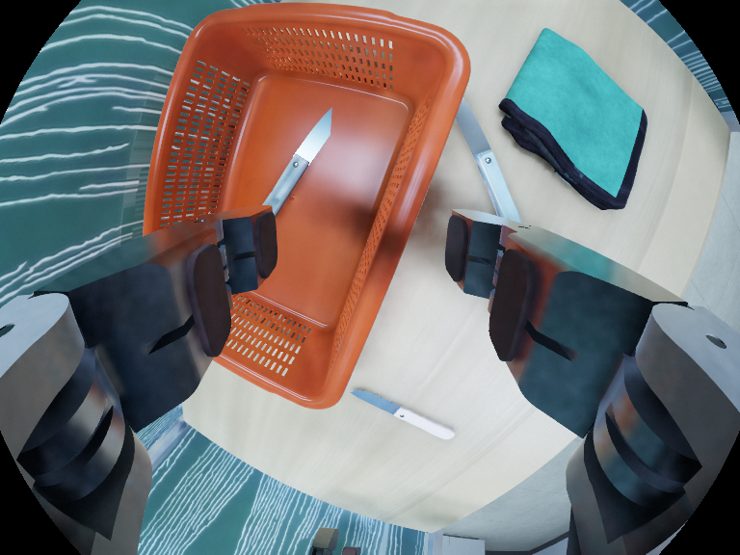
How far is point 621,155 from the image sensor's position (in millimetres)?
186

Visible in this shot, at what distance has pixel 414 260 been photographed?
0.293 meters

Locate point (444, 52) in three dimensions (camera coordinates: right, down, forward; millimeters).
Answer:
(51, -153, 139)

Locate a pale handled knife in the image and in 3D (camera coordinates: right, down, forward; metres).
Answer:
(400, 412), at (0.042, 0.189, 0.352)

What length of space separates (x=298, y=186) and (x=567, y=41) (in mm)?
351

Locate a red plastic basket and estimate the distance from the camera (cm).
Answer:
[370, 181], 27.1 cm

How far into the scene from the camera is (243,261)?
109 mm

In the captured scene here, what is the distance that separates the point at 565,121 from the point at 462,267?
211mm

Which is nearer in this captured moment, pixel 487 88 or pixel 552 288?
pixel 552 288

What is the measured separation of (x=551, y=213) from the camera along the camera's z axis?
24.7 cm

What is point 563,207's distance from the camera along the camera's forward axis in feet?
0.795

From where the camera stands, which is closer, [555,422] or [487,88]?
[487,88]

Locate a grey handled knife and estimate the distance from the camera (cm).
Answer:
(300, 167), 27.1 cm

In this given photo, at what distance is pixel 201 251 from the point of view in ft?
0.198

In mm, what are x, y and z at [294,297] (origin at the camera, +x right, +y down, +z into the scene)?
(-93, 24, 330)

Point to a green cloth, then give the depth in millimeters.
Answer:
[601,122], 177 millimeters

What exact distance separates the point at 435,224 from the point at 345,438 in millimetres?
364

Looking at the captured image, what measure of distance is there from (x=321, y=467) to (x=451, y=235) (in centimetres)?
52.6

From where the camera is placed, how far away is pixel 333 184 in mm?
279

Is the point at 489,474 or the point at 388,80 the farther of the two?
the point at 489,474

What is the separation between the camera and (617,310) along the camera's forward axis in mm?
37

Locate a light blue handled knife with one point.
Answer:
[504,207]
